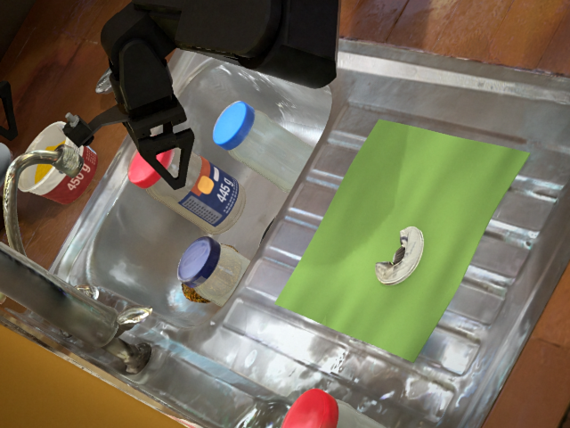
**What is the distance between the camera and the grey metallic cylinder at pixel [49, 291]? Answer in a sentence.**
From the viewpoint of this photo, the grey metallic cylinder at pixel [49, 291] is 2.18 m away.

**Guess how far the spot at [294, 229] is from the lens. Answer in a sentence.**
The z-distance from the camera to the spot at [294, 229] is 2.20 m.

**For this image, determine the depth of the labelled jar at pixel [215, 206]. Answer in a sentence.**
The depth of the labelled jar at pixel [215, 206] is 2.24 m.

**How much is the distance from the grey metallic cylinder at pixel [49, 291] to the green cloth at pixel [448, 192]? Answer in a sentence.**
The grey metallic cylinder at pixel [49, 291] and the green cloth at pixel [448, 192] are 0.51 m apart.

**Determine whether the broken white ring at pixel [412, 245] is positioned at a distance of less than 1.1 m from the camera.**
no

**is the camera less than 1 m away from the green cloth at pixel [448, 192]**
no

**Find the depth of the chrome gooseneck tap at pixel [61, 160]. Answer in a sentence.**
The camera is separated from the chrome gooseneck tap at pixel [61, 160] by 2.30 m.

